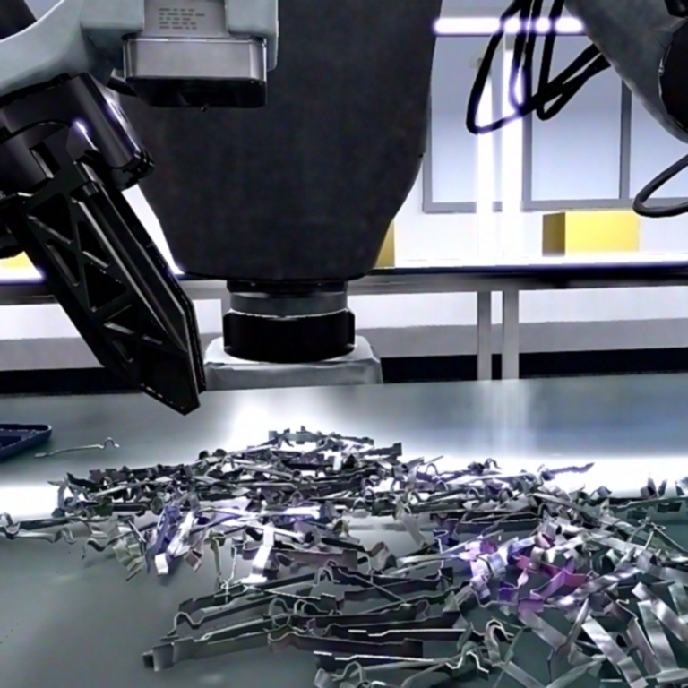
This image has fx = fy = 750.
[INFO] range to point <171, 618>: 0.17m
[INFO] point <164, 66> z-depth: 0.22m
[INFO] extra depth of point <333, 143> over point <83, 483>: 0.19m
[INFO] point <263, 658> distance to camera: 0.15m
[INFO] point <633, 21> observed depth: 0.39m
